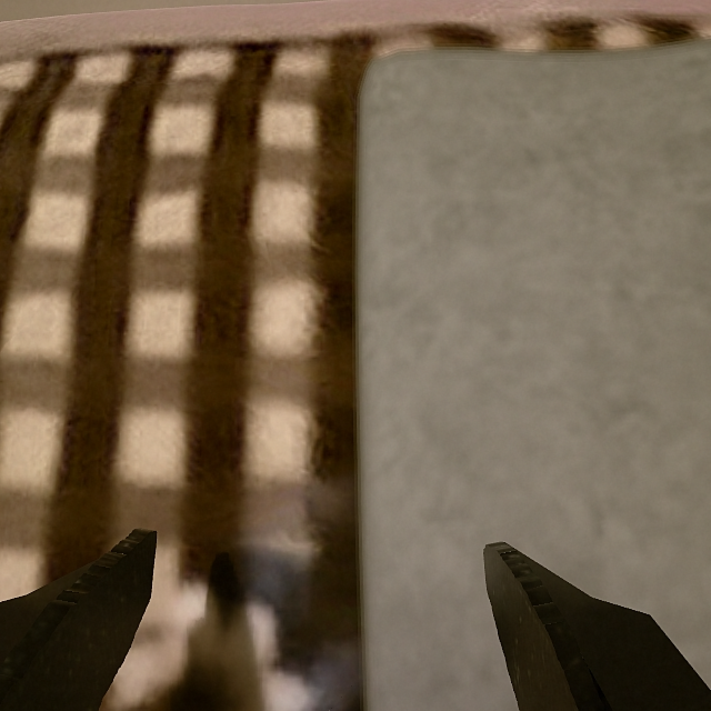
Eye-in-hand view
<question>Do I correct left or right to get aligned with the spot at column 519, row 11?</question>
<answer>right</answer>
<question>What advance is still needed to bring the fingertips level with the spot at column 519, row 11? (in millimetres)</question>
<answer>98 millimetres</answer>
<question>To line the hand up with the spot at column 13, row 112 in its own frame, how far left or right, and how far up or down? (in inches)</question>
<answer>left by 3.6 inches / up by 3.7 inches</answer>
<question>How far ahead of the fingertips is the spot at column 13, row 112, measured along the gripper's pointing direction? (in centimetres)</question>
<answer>8.3 centimetres</answer>
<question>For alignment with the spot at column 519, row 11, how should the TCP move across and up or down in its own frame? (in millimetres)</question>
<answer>right by 56 millimetres / up by 125 millimetres</answer>
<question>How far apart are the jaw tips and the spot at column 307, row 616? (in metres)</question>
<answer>0.029 metres</answer>
